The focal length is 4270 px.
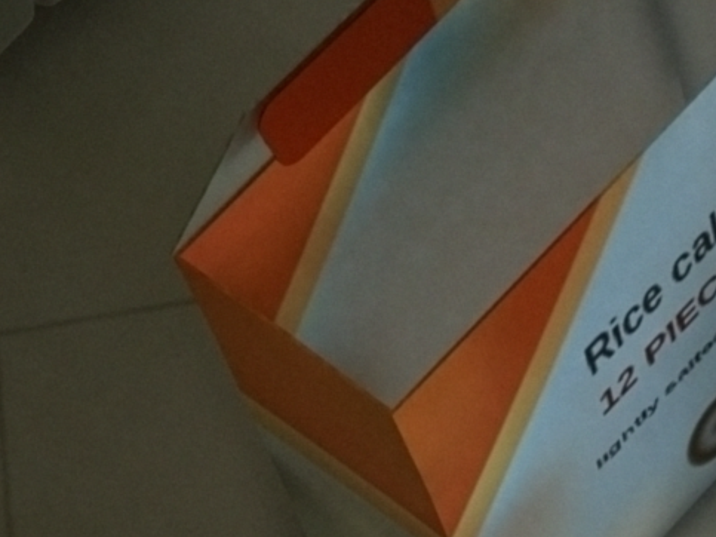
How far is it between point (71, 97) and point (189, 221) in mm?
200

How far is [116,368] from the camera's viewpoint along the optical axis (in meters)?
0.924

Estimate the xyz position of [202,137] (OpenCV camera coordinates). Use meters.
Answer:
(-0.035, -0.029, 0.950)

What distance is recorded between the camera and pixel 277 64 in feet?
3.138

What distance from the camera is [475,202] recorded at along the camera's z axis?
0.856 meters

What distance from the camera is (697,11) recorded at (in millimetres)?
857

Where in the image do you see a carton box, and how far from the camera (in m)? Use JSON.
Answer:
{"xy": [567, 313], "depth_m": 0.786}

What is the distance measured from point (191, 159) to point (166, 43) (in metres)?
0.032

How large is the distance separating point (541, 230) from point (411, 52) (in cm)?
9.1

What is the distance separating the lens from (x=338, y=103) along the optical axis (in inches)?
29.35

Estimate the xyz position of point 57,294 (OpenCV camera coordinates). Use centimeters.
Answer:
(-6.6, 0.6, 93.6)

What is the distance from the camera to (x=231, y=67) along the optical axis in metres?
0.959

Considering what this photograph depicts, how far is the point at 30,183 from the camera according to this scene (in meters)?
0.953

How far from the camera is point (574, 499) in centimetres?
83.3

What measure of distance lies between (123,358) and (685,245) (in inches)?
6.43
